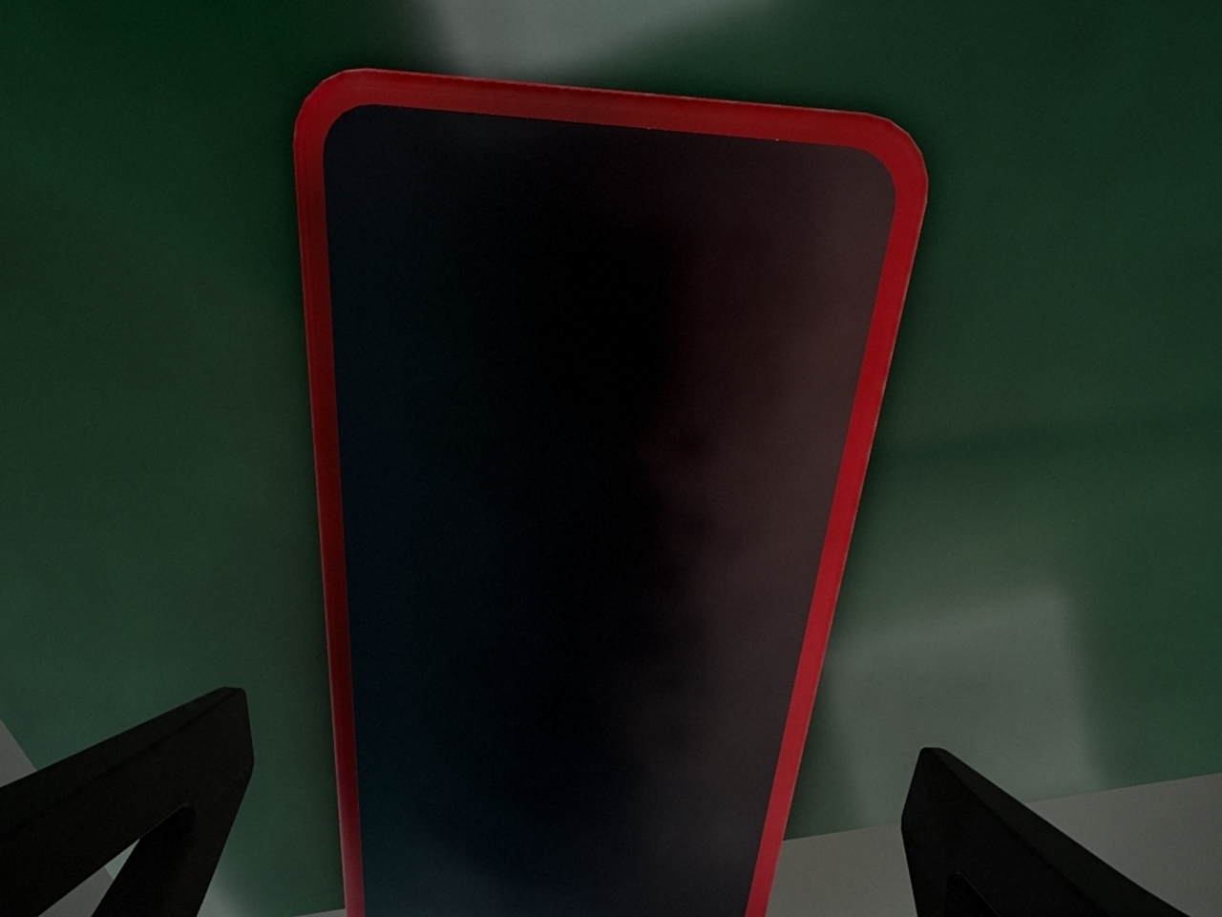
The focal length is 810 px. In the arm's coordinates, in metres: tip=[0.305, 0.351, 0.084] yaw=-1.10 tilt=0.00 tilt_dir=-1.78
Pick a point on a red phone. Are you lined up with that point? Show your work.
Red phone: at (575, 600)
Where the gripper would land: (590, 641)
Offset right in the image ≈ -0.003 m
Offset up in the image ≈ 0.008 m
Image right, in the arm's axes = (cos(yaw), sin(yaw)) = (cos(-1.10), sin(-1.10)) = (0.454, -0.891)
Image up, in the arm's axes = (-sin(yaw), cos(yaw)) = (0.891, 0.454)
Move = offset right · image right + offset up · image up = -0.003 · (0.454, -0.891) + 0.008 · (0.891, 0.454) = (0.006, 0.006) m
Target = tip + move = (0.305, 0.351) + (0.006, 0.006) = (0.311, 0.357) m
Length of the move = √(0.006² + 0.006²) = 0.008 m
Lined up (within 0.02 m)? 0.008 < 0.02, so yes
